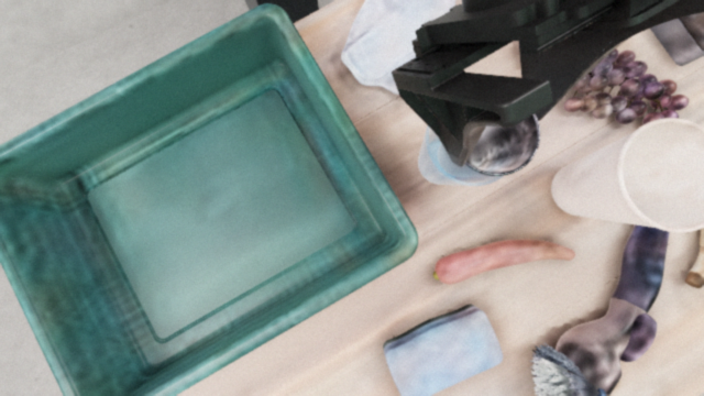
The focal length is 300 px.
Between the dark purple grapes at column 589, row 84 and the sponge at column 473, row 350, the distance is 31.6 cm.
Between the spot at column 369, row 332 and the spot at column 426, row 119, the nearer to the camera turns out to be the spot at column 426, row 119.
The z-distance from the camera to the sponge at column 473, row 350 is 30.8 cm.
From where the picture was taken, the dark purple grapes at column 589, row 84 is about 33.9 cm away.
